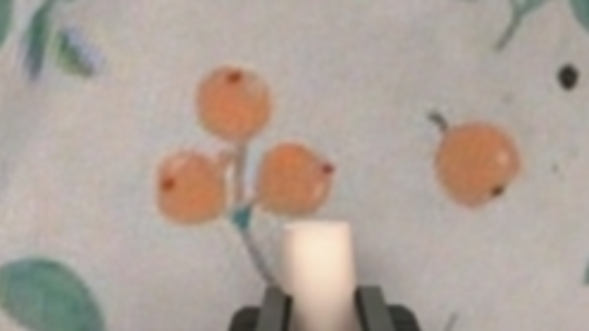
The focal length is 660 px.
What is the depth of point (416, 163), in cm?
18.9
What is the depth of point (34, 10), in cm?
17.8
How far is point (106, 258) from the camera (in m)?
0.194
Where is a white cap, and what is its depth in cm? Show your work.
Position in the image: (320, 267)
Edge pixels: (281, 285), (357, 285)
Span in the image = 357 - 281 = 76 px
Actual span ≈ 1.7 cm
Distance = focal length · actual span / span in the image = 660 · 1.7 / 76 = 14.8 cm
